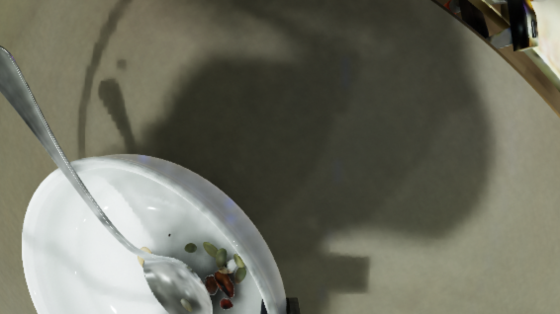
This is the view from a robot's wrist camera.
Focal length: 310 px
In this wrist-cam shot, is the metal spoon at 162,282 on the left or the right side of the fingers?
It's left for the metal spoon at 162,282.
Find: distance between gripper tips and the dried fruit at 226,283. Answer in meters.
The fingertips are 0.040 meters from the dried fruit at 226,283.
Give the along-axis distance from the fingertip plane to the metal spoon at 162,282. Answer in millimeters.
Around 36 millimeters to go.
